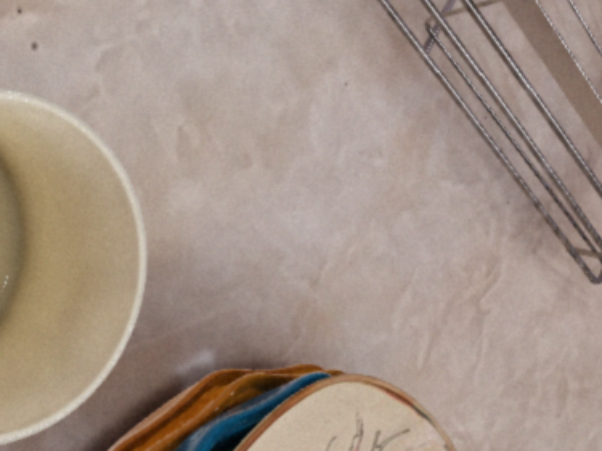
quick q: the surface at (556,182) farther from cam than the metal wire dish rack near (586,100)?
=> Yes
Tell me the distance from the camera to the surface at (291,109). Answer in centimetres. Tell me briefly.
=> Somewhere near 43.8 centimeters.
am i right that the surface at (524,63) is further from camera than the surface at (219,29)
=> Yes
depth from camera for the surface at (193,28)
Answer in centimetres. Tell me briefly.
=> 40.1 centimeters, roughly.
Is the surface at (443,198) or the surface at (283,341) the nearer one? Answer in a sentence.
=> The surface at (283,341) is nearer the lens.
